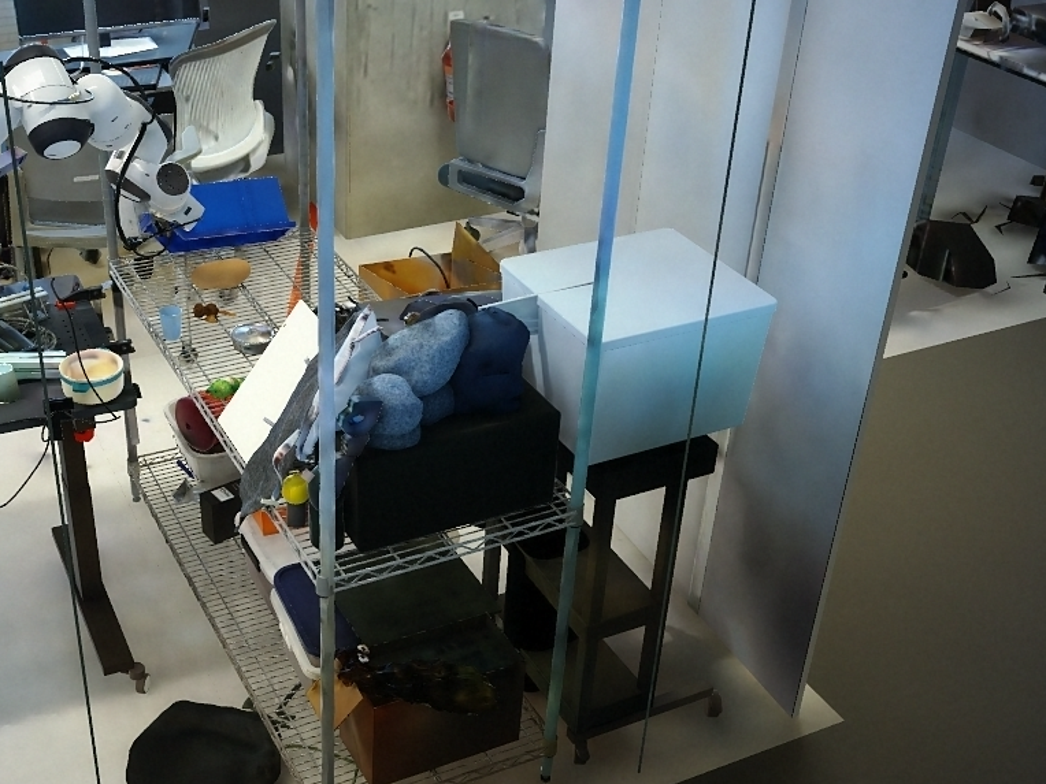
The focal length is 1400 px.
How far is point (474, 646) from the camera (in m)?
2.87
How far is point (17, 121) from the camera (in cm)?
256.0
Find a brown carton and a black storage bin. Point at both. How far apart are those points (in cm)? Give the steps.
Brown carton: at (457, 713), depth ≈ 265.8 cm
Black storage bin: at (405, 505), depth ≈ 243.4 cm
Difference in the image plane ≈ 41.8 cm
Depth difference = 265.8 - 243.4 = 22.4 cm
Total distance = sqrt(difference in the image plane^2 + depth difference^2) = sqrt(41.8^2 + 22.4^2) = 47.4 cm
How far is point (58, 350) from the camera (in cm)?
293.1
